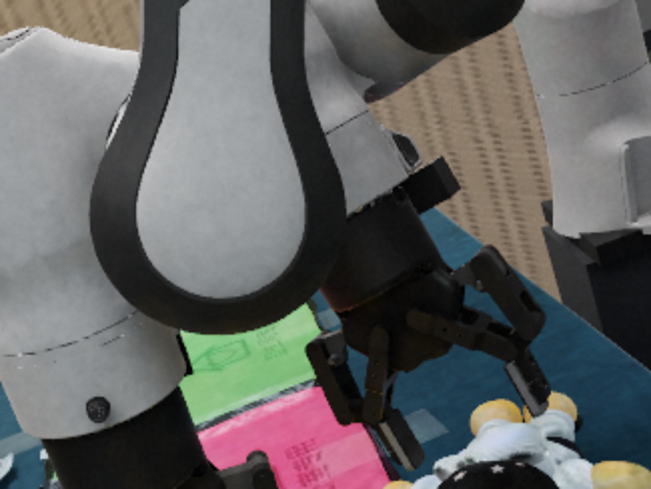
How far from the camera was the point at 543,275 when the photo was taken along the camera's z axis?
1.977m

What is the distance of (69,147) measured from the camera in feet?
1.698

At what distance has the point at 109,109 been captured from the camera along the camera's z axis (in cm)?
52.9

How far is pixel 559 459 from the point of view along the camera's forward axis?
72.1 centimetres

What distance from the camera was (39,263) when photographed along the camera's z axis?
0.516 metres

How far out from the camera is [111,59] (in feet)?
1.734

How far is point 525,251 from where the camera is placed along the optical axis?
6.432 feet

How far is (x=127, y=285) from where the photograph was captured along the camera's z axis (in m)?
0.455

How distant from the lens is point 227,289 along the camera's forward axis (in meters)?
0.442
